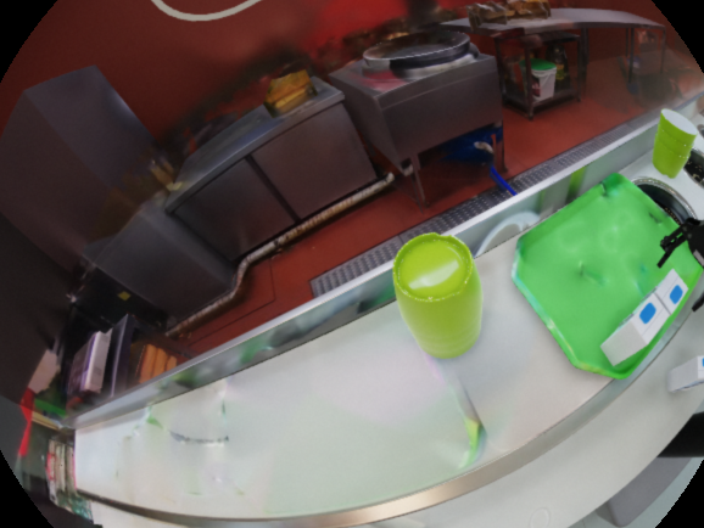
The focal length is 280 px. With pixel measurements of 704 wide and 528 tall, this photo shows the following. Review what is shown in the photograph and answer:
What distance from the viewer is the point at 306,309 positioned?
424 mm

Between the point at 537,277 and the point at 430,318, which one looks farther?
the point at 537,277

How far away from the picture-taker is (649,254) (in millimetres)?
287

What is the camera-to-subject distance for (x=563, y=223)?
1.320 feet

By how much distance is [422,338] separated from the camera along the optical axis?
33.2 centimetres

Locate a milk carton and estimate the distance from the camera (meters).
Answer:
(661, 290), 0.187 meters

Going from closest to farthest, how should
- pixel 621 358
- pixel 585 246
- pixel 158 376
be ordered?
pixel 621 358, pixel 585 246, pixel 158 376

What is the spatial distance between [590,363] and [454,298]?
263 millimetres

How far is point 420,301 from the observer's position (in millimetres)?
255

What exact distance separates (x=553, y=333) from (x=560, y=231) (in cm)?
20.4

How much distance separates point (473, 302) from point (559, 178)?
0.32 m

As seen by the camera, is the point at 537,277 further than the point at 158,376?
No

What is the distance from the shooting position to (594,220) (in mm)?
374

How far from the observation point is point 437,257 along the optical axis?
0.28 m

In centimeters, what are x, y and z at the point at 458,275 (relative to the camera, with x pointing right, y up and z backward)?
(10.6, -1.1, -26.0)

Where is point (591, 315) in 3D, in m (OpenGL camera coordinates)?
(0.368, -0.079, -0.305)

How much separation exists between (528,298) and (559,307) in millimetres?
59

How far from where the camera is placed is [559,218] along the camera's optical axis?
15.83 inches
